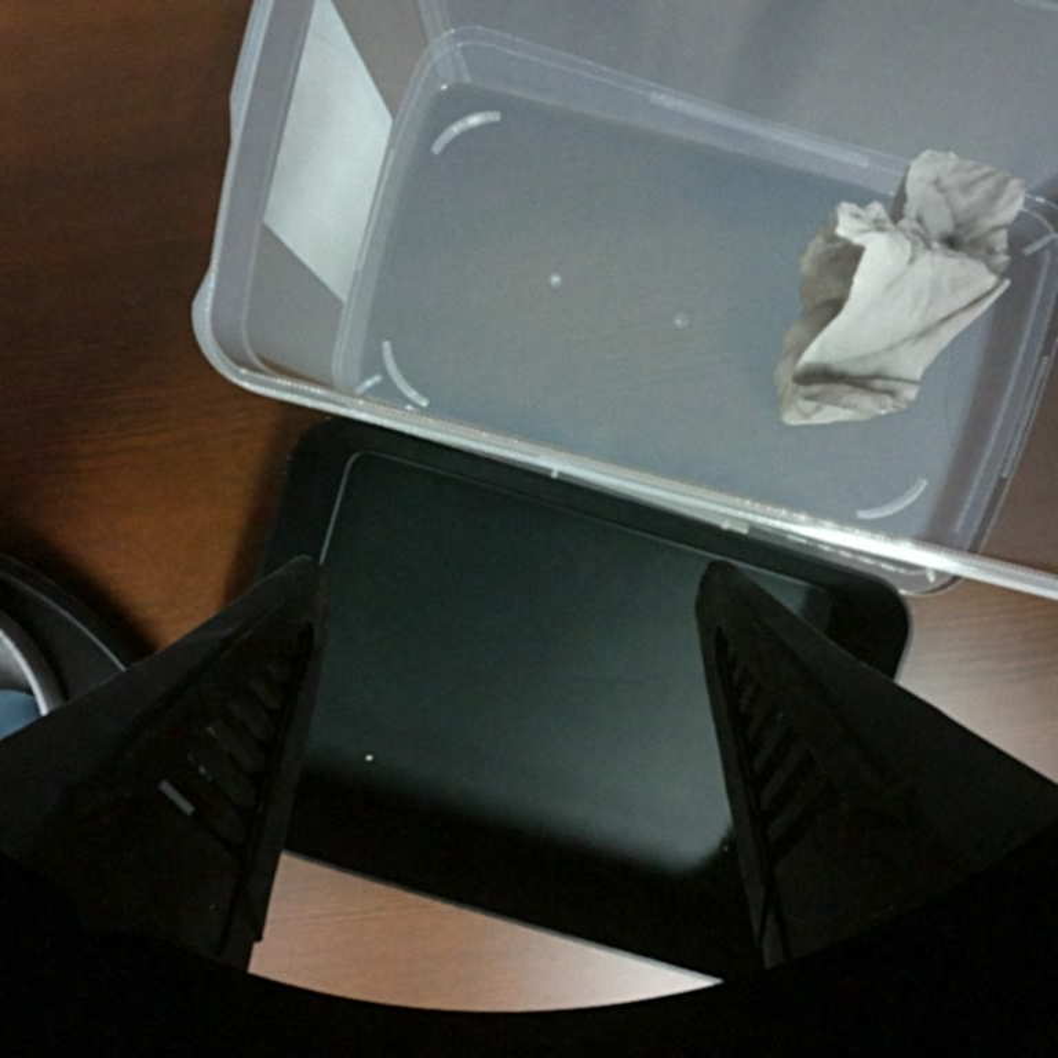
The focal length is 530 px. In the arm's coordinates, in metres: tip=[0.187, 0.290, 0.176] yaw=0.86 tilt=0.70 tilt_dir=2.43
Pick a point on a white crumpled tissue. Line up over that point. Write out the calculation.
White crumpled tissue: at (937, 219)
Where the gripper would land: (523, 542)
Gap right in the image ≈ 0.164 m
Gap up in the image ≈ 0.129 m
Image right, in the arm's axes = (cos(yaw), sin(yaw)) = (cos(0.86), sin(0.86)) = (0.652, 0.758)
Image up, in the arm's axes = (-sin(yaw), cos(yaw)) = (-0.758, 0.652)
Move = gap right × image right + gap up × image up = 0.164 × (0.652, 0.758) + 0.129 × (-0.758, 0.652) = (0.009, 0.208) m
Target = tip + move = (0.187, 0.290) + (0.009, 0.208) = (0.196, 0.498) m
Distance to move = √(0.009² + 0.208²) = 0.208 m
Lined up to begin with (within 0.02 m)? 0.208 ≥ 0.02, so no
